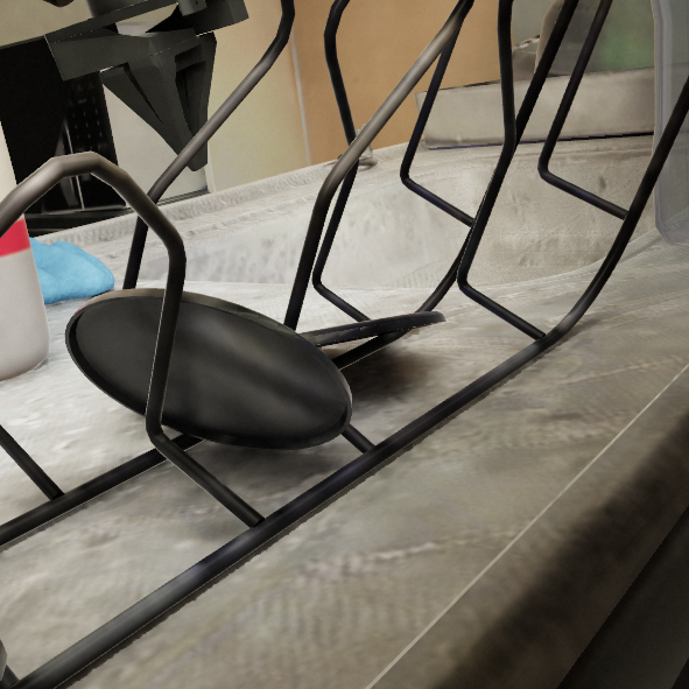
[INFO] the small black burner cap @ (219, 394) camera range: 22.8 cm
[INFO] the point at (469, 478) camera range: 21.5 cm
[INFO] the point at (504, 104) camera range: 26.7 cm
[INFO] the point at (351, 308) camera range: 32.9 cm
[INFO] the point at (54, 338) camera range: 40.1 cm
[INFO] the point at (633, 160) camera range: 80.7 cm
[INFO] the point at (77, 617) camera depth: 17.6 cm
